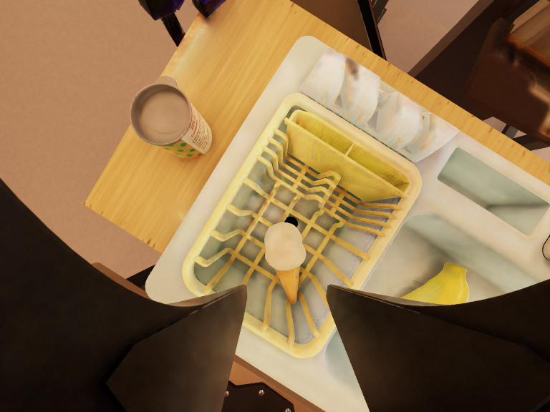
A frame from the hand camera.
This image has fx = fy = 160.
Prompt: Compute the depth of the can @ (172, 108) in camera coordinates. Tell me briefly.
Response: Measured from the camera, the can @ (172, 108) is 16.9 cm away.

Prompt: How far back from the lens is the toy ice cream cone @ (278, 240)? Answer in a sentence.
Response: In this image, the depth of the toy ice cream cone @ (278, 240) is roughly 14.2 cm.

Prompt: Tell me how far into the scene the spot at pixel (186, 259) sits, measured from the camera. Answer in a sentence.
Response: Looking through the camera, the spot at pixel (186, 259) is about 12.9 cm away.

Prompt: how far apart the spot at pixel (54, 275) and the can @ (172, 108)
Reply in plain English.
Response: Straight-line distance, the spot at pixel (54, 275) to the can @ (172, 108): 20.7 cm.

Prompt: Estimate the camera's range to the yellow dish rack @ (384, 166). Answer in a sentence.
Response: The camera sees the yellow dish rack @ (384, 166) at a depth of 13.1 cm.

Prompt: Tell me the distance from the camera to the spot at pixel (307, 104). Answer in a sentence.
Response: The distance between the lens and the spot at pixel (307, 104) is 12.8 cm.

